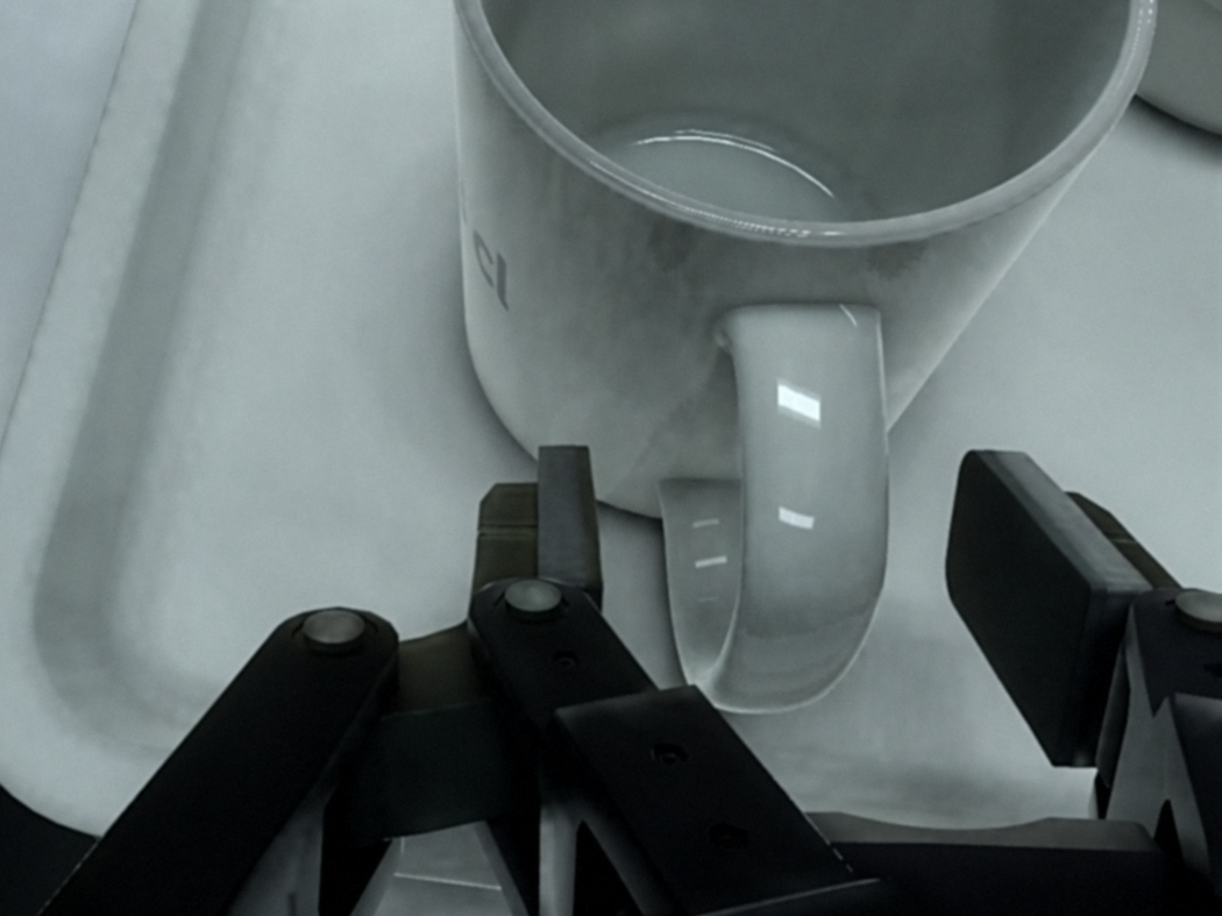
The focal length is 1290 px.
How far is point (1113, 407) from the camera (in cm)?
22.9
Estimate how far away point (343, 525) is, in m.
0.22
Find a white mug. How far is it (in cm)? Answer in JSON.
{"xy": [776, 122], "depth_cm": 23.9}
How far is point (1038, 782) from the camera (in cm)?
20.3
